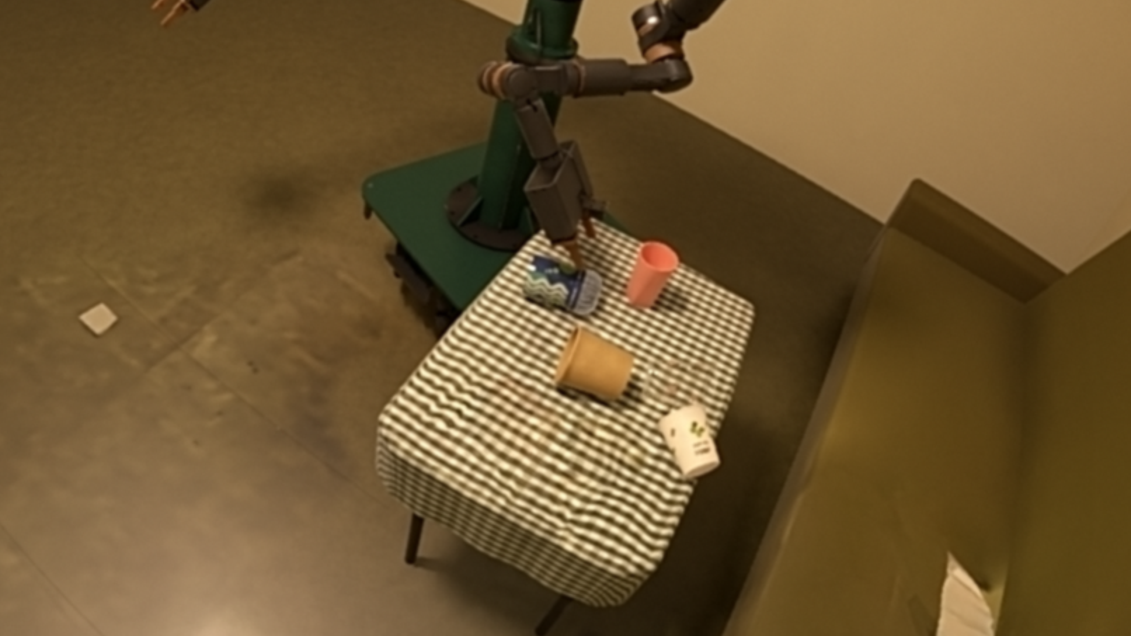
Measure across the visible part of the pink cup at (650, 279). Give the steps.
Physical size ≈ 11.0 cm
Edges: (641, 307), (662, 244)
Size in the image = √((662 − 641)² + (307 − 244)²) = 66 px
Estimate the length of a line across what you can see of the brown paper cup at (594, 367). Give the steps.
Physical size ≈ 7.6 cm
Edges: (585, 391), (605, 341)
Size in the image = √((605 − 585)² + (391 − 341)²) = 54 px
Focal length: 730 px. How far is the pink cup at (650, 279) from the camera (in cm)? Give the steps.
Depth = focal length × physical size / size in the image = 730 × 11.0 / 66 = 121.7 cm
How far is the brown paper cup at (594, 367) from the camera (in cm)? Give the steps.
Depth = focal length × physical size / size in the image = 730 × 7.6 / 54 = 102.7 cm
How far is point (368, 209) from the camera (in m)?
1.651
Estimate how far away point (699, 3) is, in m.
1.002
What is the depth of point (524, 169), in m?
1.487
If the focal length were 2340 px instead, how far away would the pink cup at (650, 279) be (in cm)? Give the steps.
Depth = focal length × physical size / size in the image = 2340 × 11.0 / 66 = 390.0 cm
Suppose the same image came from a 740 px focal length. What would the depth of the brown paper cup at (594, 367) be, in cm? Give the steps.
Depth = focal length × physical size / size in the image = 740 × 7.6 / 54 = 104.1 cm
